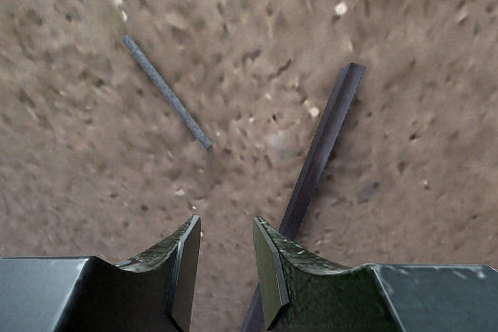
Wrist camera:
How much does the wrist need to advance for the fingertips to be even with the thin gray metal rod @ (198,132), in cm?
14.5

How far forward, along the gripper's axis, is the dark steel bar @ (294,216) from the tips of the jaws, in cm?
7.2

Must the end effector translate rightward to align with pixel (105,90)? Reply YES or NO.
NO

How far forward is pixel (144,113), measured from the fingertips along where the gripper points, in cm?
16.5

In which lateral direction, left or right, does the thin gray metal rod sit relative to the gripper?
left

Are my finger tips less than 8.6 cm off from pixel (333,91)? Reply YES or NO.
NO

